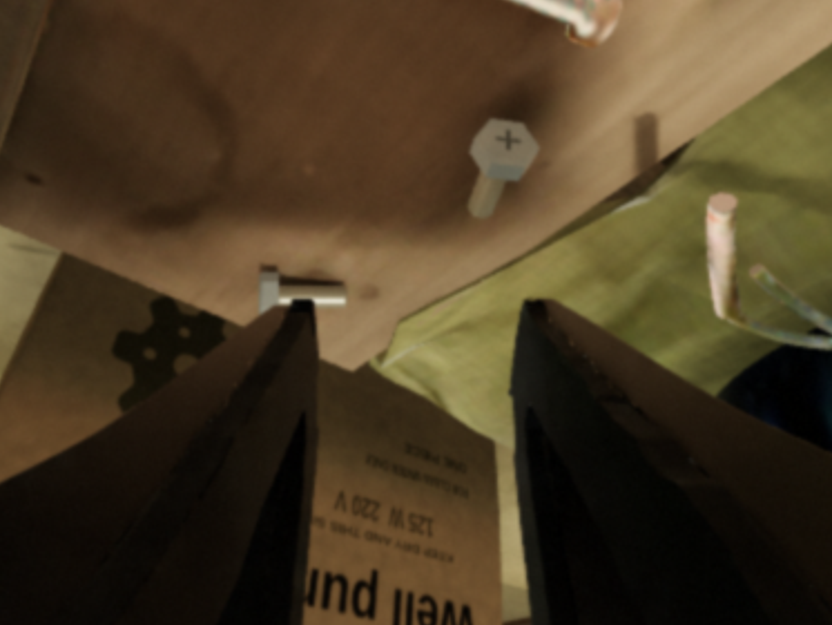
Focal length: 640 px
* **the short bolt located at 500,143 distance from fingertips:** 4.0 cm.
* **finger-to-spot at pixel 398,351 gap:** 8.5 cm.
* **the spot at pixel 821,380 fingertip range:** 10.1 cm.
